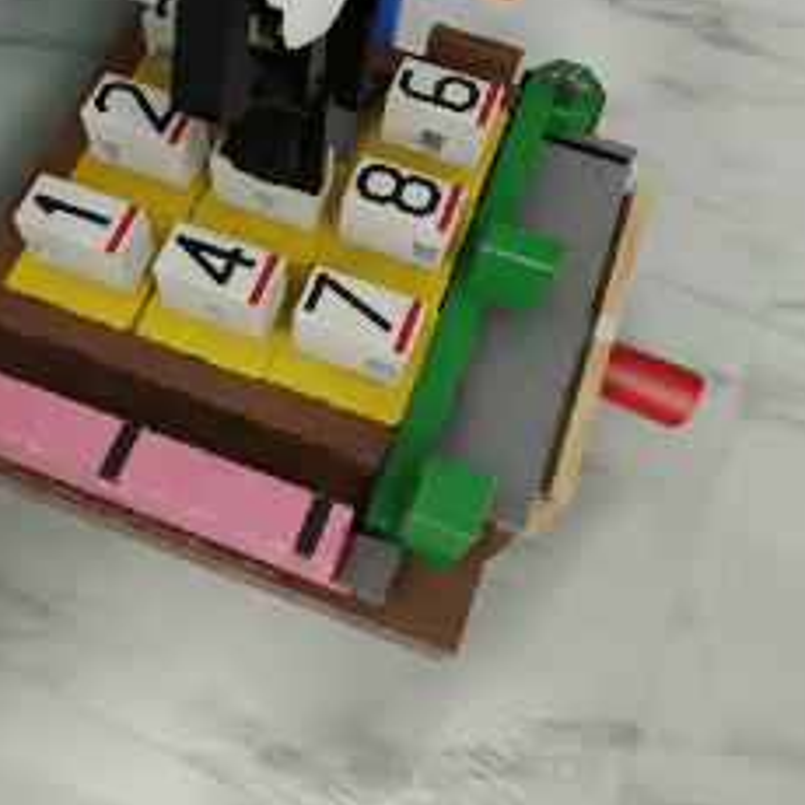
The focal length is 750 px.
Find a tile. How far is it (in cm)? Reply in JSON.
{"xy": [355, 330], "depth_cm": 23.0}
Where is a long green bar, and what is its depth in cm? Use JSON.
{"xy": [488, 267], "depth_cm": 24.5}
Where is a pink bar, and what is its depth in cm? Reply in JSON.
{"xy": [103, 467], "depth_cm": 21.4}
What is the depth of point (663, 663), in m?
0.312
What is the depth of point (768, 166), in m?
0.406
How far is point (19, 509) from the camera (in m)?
0.328
